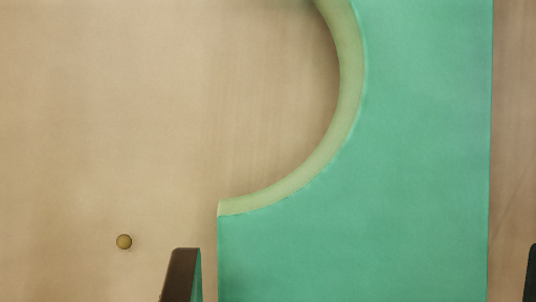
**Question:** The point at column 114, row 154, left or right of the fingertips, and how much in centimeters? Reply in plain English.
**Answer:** The off-center distance of the point at column 114, row 154 from the gripper centerline is 7.3 cm to the left.

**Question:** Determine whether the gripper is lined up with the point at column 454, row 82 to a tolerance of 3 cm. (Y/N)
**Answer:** N

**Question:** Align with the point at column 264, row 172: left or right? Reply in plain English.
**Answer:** The point at column 264, row 172 lies to the gripper's left.

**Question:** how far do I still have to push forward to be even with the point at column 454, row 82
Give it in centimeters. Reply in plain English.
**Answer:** Along the gripper's pointing direction, the point at column 454, row 82 lies ahead of the fingertips by 0.5 cm.

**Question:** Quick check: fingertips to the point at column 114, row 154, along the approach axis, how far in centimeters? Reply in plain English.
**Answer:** Only counting the approach direction, the point at column 114, row 154 is forward of the fingertip plane by 3.7 cm.

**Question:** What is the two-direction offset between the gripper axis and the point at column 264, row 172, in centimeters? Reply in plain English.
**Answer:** The sideways and vertical offset from the gripper's axis to the point at column 264, row 172 is 2.4 cm to the left and 1.3 cm up.

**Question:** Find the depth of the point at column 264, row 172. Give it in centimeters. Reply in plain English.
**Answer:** The photo places the point at column 264, row 172 at a depth of 19.5 cm.

